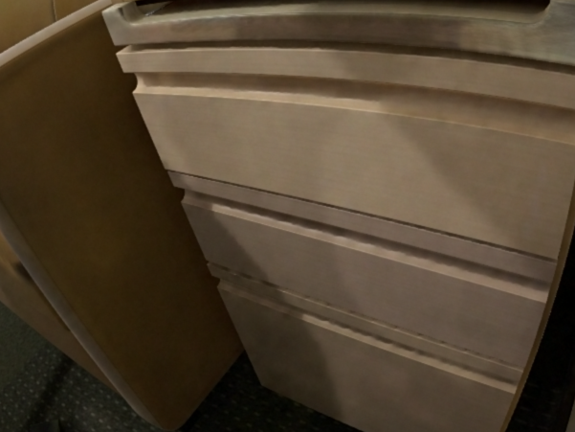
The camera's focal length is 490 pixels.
[request] Tell me which of the surface at [239, 399] and the surface at [167, 56] sits nearer to the lens.
[reply] the surface at [167, 56]
[request] Say which is more distant from the camera: the surface at [288, 199] or the surface at [154, 269].
[reply] the surface at [154, 269]
[request] Tell me the distance between the camera and the surface at [447, 327].
[reply] 16.6 inches
[request] Tell me how far into the scene the surface at [474, 417] sits, measured from the camera.
[reply] 19.4 inches
[request] What depth does the camera see the surface at [27, 107] at?
[reply] 17.0 inches
[request] What is the Euclidean distance between the surface at [167, 56] and the surface at [288, 199]?
[reply] 6.3 inches
